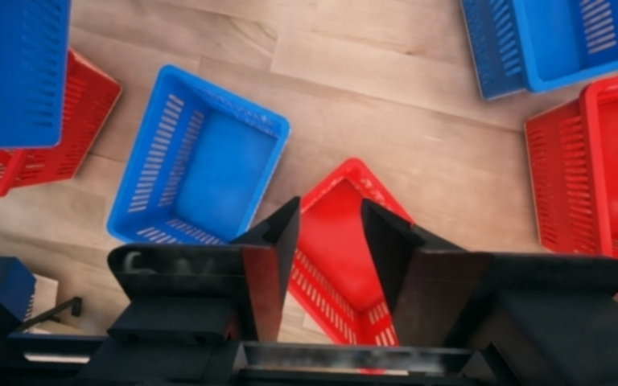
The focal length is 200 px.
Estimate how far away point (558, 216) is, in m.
0.18
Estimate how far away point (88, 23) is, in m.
0.22
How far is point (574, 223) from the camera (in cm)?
19.9
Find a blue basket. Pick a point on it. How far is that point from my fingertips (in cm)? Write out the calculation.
Where the fingertips would meet: at (331, 206), depth ~ 11.4 cm
Blue basket: at (220, 169), depth ~ 22.3 cm
Forward = object depth - fingertip depth = 22.3 - 11.4 = 10.9 cm
Right of the fingertips ~ -11.1 cm
Down from the fingertips ~ -3.4 cm
Straight-line distance = sqrt(forward**2 + right**2 + down**2) = sqrt(10.9**2 + (-11.1)**2 + (-3.4)**2) = 15.9 cm
